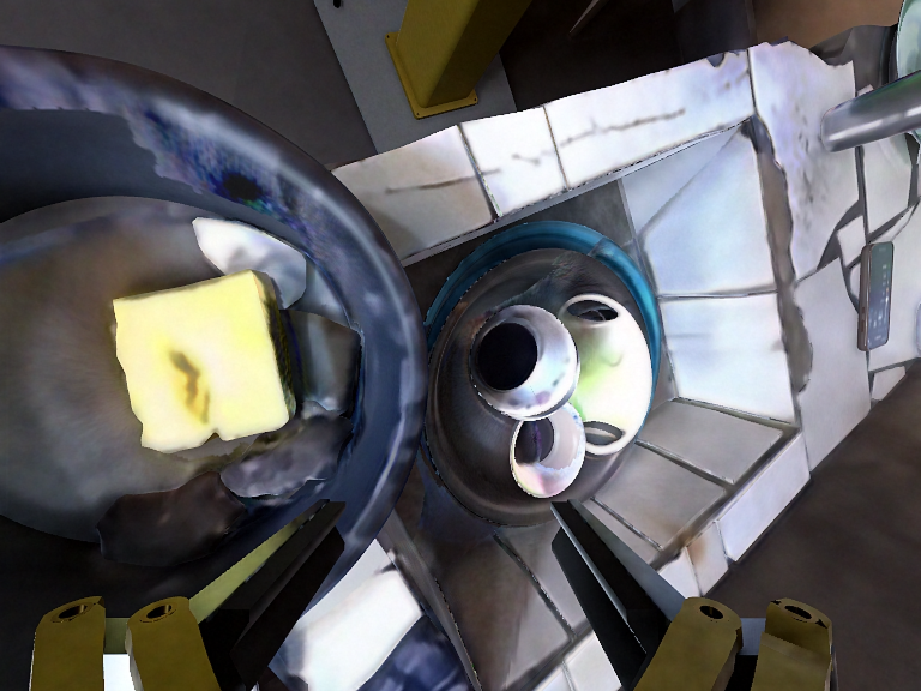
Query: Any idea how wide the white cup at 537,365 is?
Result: 0.143m.
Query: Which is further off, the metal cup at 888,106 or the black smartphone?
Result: The black smartphone.
